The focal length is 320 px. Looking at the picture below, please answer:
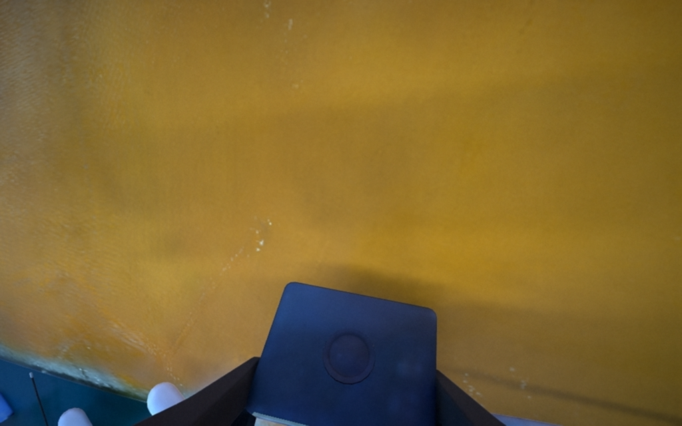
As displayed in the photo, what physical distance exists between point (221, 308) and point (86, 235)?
0.118m

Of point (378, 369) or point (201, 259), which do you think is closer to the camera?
point (378, 369)

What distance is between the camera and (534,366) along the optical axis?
0.129m

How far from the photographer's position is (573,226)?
0.378ft

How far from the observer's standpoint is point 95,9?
0.579 feet

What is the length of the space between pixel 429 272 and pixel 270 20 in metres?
0.132

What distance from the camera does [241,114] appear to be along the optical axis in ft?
0.511

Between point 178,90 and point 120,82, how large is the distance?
0.141 ft

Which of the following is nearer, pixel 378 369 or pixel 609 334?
pixel 378 369

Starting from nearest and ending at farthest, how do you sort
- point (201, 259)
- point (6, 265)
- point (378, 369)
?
point (378, 369) < point (201, 259) < point (6, 265)

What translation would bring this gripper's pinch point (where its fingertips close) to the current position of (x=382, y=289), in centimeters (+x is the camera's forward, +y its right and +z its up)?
(4.3, 1.8, 1.9)

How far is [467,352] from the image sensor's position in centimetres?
13.8

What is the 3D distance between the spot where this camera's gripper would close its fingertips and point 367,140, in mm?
92

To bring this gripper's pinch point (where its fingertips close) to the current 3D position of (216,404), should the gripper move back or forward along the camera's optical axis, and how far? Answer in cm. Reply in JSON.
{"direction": "back", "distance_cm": 3.4}

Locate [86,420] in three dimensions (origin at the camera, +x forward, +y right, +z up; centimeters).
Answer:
(23.0, -18.5, -15.1)

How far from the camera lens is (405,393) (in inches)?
3.55

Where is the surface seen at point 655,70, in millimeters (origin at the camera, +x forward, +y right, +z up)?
(100, 99, 45)

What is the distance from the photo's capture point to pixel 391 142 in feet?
0.436

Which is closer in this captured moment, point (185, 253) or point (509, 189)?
point (509, 189)

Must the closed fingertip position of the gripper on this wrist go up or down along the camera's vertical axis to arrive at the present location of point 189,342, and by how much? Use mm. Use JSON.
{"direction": "down", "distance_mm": 28}

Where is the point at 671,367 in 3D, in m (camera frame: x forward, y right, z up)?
(0.113, 0.118, -0.055)

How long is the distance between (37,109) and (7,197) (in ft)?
0.286

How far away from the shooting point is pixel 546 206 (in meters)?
0.117

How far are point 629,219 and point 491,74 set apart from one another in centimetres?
6.9

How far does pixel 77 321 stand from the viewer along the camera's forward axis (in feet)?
0.800

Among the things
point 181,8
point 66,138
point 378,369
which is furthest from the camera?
point 66,138

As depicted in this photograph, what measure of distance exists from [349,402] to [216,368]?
143mm
